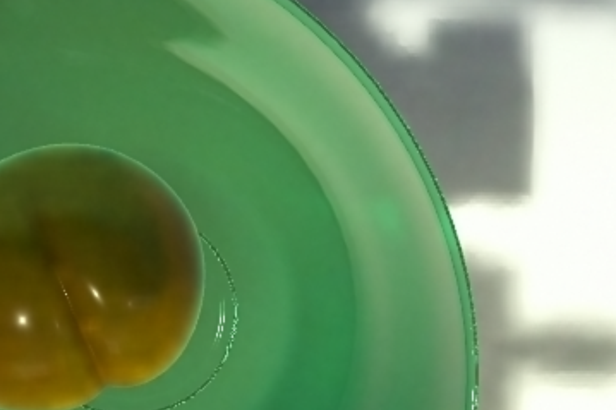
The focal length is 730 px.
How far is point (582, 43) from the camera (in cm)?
19.1
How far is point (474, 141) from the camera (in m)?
0.194
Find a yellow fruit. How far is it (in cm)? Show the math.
Position in the image: (83, 297)
Edge pixels: (15, 154), (96, 396)
Apparent size = √((96 − 15)² + (396 − 154)²) = 255 px
True size ≈ 5.2 cm
Distance from the camera = focal length × true size / apparent size = 730 × 5.2 / 255 = 14.9 cm
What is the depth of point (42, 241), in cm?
13.7
